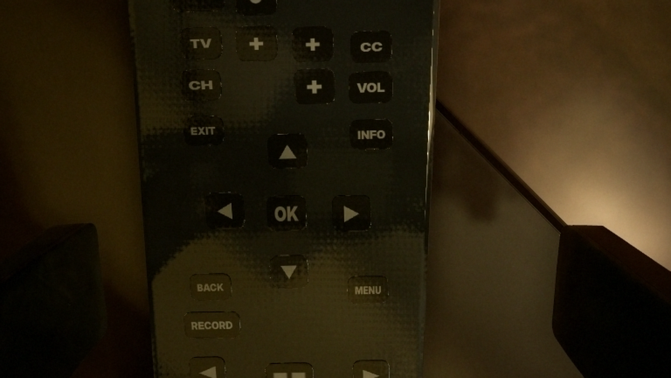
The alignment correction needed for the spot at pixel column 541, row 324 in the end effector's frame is 53 mm right and 26 mm down.
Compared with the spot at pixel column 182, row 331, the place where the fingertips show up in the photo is higher.
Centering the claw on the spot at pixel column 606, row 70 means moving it 64 mm right and 36 mm up.
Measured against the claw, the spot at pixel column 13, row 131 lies left.
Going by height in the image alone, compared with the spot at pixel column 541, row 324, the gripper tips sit higher.
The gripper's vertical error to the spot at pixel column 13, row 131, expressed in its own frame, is 21 mm up.
